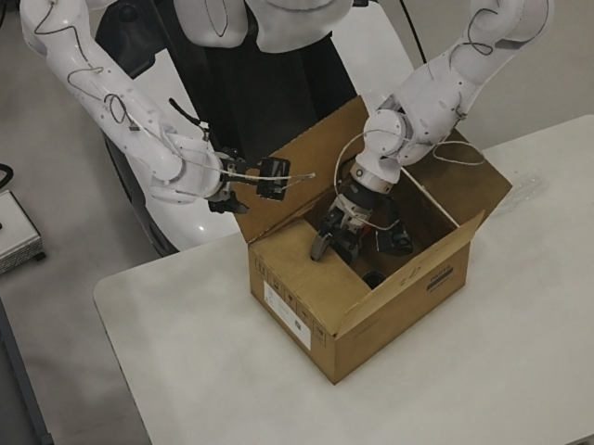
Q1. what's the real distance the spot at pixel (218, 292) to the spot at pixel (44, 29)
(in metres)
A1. The distance is about 0.71 m.

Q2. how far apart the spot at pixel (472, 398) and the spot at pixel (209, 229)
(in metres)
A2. Around 0.73 m.

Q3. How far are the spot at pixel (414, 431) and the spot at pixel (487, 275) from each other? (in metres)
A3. My estimate is 0.34 m.

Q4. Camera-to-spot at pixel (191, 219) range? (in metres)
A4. About 4.37 m.

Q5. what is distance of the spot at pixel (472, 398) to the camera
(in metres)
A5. It's about 3.89 m away.

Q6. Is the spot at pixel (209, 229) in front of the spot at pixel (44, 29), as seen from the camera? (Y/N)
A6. N

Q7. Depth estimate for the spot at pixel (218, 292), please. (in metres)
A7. I'd say 4.00 m.

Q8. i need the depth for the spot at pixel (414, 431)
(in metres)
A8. Roughly 3.85 m.

